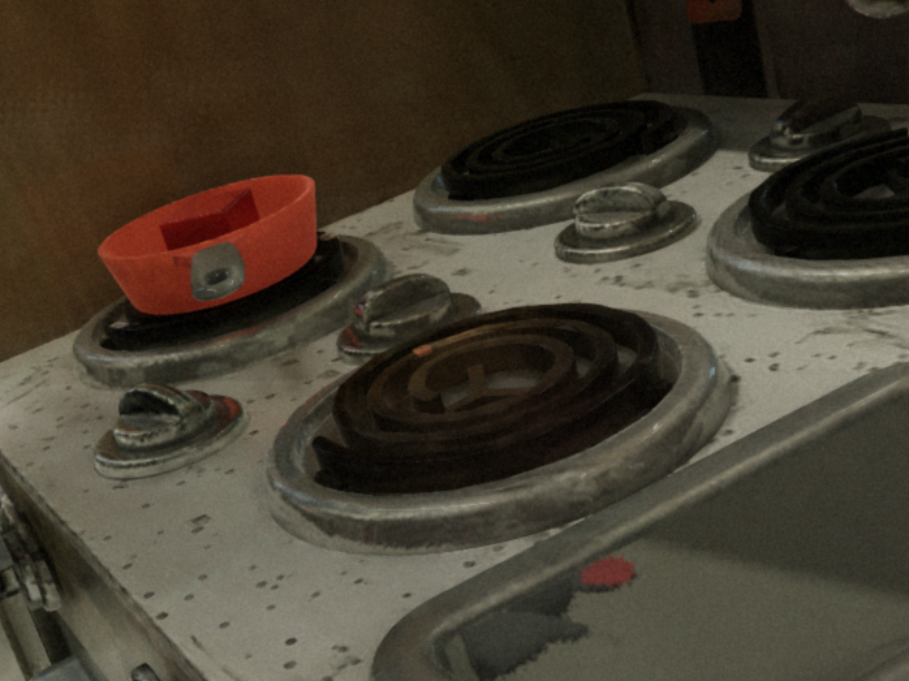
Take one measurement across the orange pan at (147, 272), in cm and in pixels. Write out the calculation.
Real span ≈ 8.2 cm
Opposite edges: (116, 280), (316, 213)
Span in pixels = √((316 - 116)² + (280 - 213)²) = 211 px
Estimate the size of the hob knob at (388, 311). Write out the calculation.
Real span ≈ 3.6 cm
Opposite edges: (354, 323), (450, 291)
Span in pixels = √((450 - 354)² + (323 - 291)²) = 101 px
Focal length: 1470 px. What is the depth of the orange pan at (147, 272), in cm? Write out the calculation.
Depth = focal length × real span / span in pixels = 1470 × 8.2 / 211 = 57.1 cm
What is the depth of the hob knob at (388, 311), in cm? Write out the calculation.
Depth = focal length × real span / span in pixels = 1470 × 3.6 / 101 = 52.4 cm
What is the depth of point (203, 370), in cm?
54.2
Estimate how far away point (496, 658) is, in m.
0.336
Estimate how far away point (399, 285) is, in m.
0.513
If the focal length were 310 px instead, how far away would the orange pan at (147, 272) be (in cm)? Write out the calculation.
Depth = focal length × real span / span in pixels = 310 × 8.2 / 211 = 12.0 cm
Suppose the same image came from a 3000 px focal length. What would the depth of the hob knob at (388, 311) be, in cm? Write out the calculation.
Depth = focal length × real span / span in pixels = 3000 × 3.6 / 101 = 106.9 cm
